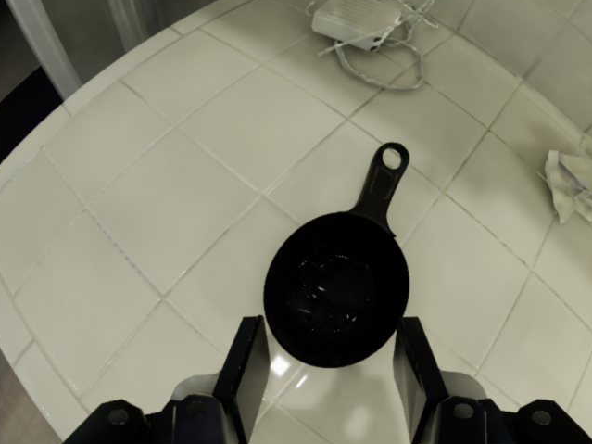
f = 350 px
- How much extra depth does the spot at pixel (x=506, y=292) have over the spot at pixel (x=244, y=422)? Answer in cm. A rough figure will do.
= 17
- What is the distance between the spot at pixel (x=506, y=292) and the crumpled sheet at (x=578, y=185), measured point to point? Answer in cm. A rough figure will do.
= 18
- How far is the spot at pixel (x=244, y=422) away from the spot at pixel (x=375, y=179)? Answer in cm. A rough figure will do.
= 19
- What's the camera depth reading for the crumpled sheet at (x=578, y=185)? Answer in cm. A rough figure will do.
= 30
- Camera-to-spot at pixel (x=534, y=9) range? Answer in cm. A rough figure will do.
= 29
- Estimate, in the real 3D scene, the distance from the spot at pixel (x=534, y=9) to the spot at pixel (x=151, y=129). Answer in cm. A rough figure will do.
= 44
